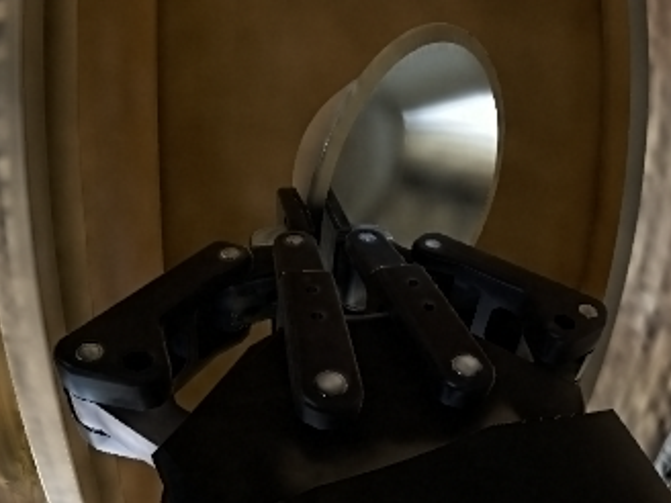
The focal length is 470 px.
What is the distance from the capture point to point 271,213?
399 millimetres

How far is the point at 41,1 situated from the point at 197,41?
0.24 m

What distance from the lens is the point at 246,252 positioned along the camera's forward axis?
11.9 cm

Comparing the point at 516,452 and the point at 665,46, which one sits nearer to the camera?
the point at 516,452

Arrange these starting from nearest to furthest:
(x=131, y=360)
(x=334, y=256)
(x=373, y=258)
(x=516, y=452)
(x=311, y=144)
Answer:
(x=516, y=452)
(x=131, y=360)
(x=373, y=258)
(x=334, y=256)
(x=311, y=144)

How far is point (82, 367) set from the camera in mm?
76

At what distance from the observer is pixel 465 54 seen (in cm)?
18.5

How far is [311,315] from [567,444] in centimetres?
5.7

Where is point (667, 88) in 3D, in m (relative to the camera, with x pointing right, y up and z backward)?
(0.122, 0.048, -0.132)

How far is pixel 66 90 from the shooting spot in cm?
12.2

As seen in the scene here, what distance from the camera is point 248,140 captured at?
14.69 inches

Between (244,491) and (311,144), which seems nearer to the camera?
(244,491)

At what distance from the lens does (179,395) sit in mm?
438

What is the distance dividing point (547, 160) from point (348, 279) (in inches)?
16.07

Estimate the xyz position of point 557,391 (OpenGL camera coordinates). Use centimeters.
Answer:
(4.6, -2.9, -8.7)

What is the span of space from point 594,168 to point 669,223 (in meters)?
0.40

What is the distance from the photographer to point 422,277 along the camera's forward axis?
0.11m

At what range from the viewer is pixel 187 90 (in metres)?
0.35

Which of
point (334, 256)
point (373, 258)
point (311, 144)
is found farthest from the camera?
point (311, 144)

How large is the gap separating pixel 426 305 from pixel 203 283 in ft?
0.17

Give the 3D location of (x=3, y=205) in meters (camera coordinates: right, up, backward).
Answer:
(-0.097, 0.011, -0.113)

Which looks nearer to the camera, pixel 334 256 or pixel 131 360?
pixel 131 360

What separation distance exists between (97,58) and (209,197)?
23.8cm
